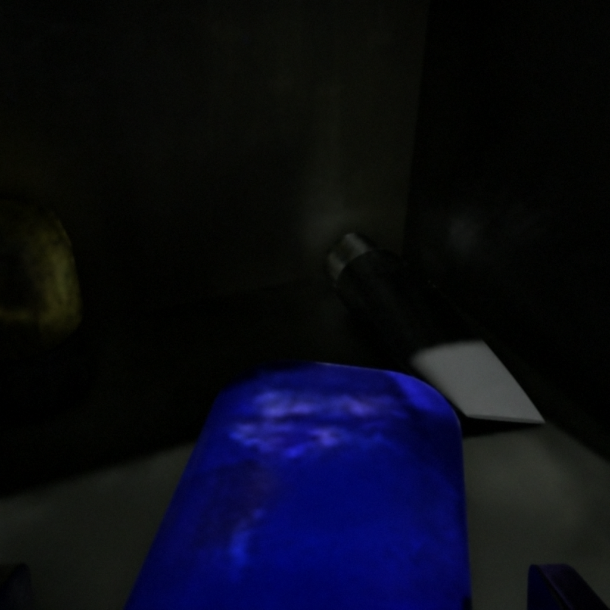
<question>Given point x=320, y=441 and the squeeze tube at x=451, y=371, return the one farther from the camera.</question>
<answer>squeeze tube at x=451, y=371</answer>
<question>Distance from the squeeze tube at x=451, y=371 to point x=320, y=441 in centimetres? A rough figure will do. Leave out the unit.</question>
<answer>6</answer>
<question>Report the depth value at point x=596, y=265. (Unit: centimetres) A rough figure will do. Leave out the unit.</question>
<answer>20</answer>
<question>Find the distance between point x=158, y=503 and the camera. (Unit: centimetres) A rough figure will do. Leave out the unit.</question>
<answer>18</answer>
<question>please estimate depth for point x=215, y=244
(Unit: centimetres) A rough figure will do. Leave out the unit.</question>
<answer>26</answer>
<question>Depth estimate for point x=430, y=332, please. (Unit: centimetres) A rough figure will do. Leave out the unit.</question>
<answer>22</answer>
